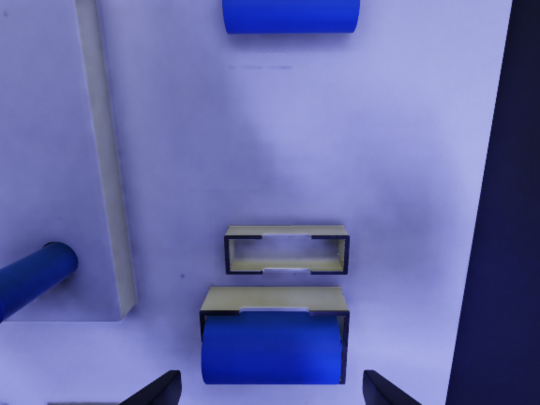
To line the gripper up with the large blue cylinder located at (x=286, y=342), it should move 1 centimeter right and 1 centimeter up.
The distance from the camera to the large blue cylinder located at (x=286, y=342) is 12 centimeters.
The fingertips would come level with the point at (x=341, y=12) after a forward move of 2 centimeters.
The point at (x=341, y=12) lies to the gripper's right.
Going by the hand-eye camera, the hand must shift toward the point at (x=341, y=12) up.
